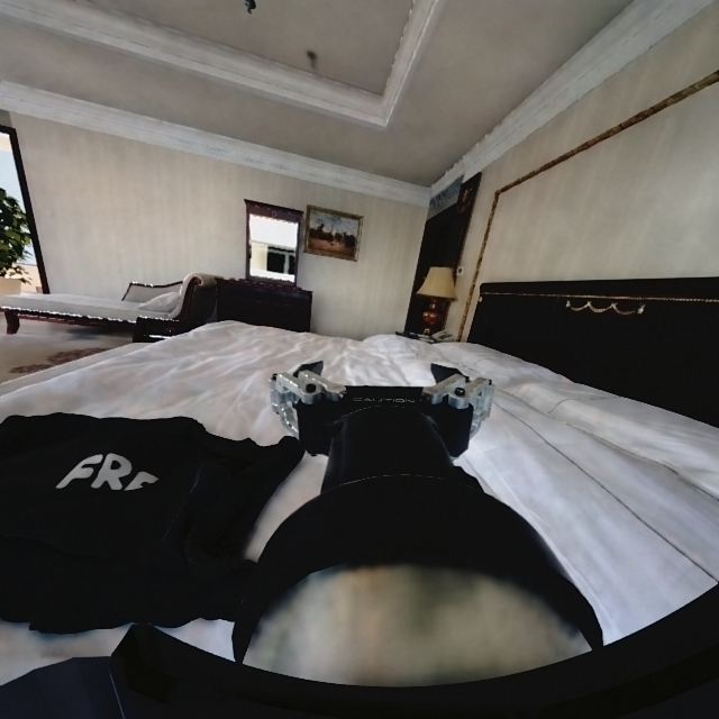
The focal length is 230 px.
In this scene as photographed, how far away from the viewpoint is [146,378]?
0.702 metres

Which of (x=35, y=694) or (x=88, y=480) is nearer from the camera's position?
(x=35, y=694)

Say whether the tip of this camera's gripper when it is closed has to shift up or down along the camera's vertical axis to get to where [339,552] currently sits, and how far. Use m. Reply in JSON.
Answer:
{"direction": "down", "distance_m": 0.028}

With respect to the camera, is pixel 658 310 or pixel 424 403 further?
pixel 658 310

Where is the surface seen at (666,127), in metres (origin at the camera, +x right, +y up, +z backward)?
(1.402, 1.059, -1.064)

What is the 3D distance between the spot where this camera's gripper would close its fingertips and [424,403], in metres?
0.120

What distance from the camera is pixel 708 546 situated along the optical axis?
1.163 feet

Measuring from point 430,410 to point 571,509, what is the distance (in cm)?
47.4

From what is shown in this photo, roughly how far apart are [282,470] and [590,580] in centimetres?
47.5

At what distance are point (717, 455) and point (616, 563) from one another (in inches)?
26.03

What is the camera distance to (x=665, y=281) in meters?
0.979

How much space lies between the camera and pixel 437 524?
1.43 inches

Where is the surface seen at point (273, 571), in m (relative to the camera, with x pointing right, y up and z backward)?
(-0.014, -0.035, -0.038)

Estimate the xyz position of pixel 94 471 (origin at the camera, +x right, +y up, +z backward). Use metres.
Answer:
(-0.388, -0.164, -0.342)

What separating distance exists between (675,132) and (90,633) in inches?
88.37

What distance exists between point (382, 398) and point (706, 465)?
100.2 centimetres

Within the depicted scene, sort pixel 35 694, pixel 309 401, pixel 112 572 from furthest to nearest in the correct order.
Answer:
pixel 112 572 > pixel 309 401 > pixel 35 694

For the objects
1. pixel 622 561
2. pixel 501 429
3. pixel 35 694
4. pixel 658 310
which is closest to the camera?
pixel 35 694

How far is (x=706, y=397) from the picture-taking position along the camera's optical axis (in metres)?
0.863

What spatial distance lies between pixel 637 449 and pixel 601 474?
1.151 feet

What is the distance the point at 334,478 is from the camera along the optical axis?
6.8cm

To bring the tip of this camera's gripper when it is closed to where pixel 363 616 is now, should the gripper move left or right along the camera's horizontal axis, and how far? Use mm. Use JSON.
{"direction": "left", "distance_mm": 16}

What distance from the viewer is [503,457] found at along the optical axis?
502mm

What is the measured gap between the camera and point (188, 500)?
305 mm

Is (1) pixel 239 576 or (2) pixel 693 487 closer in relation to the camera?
(1) pixel 239 576

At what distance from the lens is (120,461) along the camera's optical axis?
356 millimetres

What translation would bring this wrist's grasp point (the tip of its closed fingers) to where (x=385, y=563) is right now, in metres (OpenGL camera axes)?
(-0.013, -0.029, 0.202)
